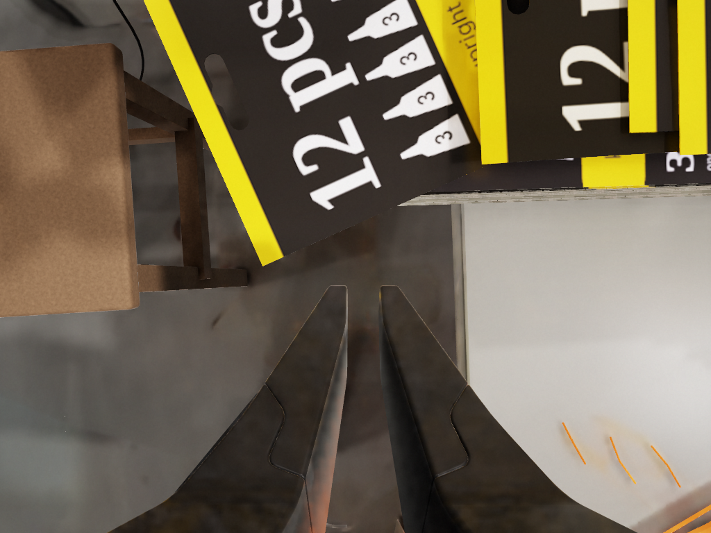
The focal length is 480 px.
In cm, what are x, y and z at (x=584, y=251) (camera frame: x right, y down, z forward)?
(9.4, -0.6, 19.6)

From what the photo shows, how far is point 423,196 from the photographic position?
16.5 centimetres

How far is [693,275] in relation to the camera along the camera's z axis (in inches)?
7.67

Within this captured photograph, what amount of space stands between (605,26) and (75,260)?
0.56 m

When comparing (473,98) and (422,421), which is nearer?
(422,421)

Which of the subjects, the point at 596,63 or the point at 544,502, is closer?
the point at 544,502

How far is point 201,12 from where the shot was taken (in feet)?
0.51

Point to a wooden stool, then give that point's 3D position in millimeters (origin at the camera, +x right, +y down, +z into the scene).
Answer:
(43, 219), at (-349, -52, 535)

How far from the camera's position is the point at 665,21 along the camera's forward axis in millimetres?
137

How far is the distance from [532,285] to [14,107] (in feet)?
1.95

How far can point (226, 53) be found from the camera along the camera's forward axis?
157mm

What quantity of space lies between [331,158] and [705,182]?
0.397 ft

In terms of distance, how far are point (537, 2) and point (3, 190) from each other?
59.7 cm

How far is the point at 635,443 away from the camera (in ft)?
0.64

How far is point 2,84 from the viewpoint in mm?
534

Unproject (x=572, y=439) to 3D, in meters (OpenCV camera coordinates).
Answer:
(0.088, 0.071, 0.195)

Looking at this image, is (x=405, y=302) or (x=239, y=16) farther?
(x=239, y=16)

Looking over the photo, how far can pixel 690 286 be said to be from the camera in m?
0.20
